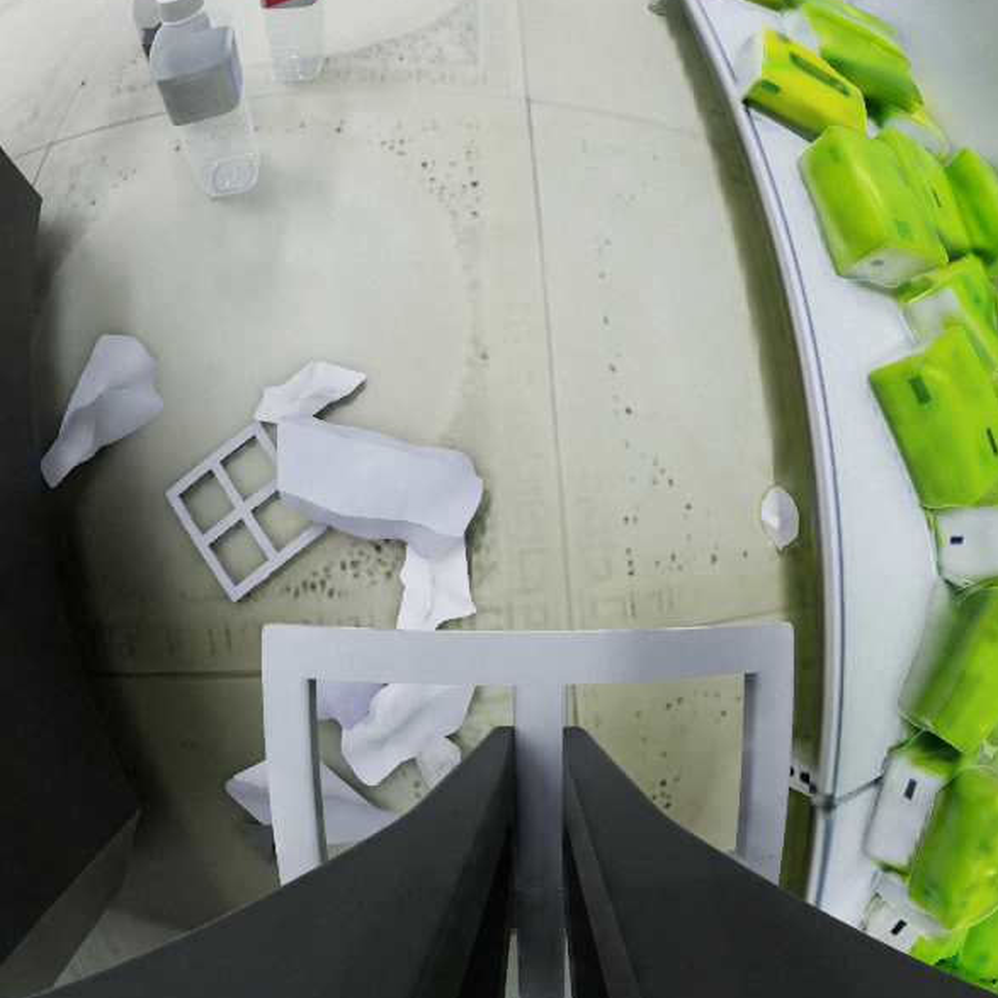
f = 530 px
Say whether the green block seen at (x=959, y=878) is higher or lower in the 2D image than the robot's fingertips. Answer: lower
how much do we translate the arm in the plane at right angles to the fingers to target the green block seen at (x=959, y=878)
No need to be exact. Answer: 10 inches right, 8 inches down
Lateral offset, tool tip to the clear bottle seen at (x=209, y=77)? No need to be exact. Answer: 8 inches left
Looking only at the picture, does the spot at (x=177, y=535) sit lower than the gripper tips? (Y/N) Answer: N
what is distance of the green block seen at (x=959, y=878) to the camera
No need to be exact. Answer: 8 inches
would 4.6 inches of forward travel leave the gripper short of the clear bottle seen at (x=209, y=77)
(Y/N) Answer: Y
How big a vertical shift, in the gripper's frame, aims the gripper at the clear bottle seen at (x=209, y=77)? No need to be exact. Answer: 11 inches up
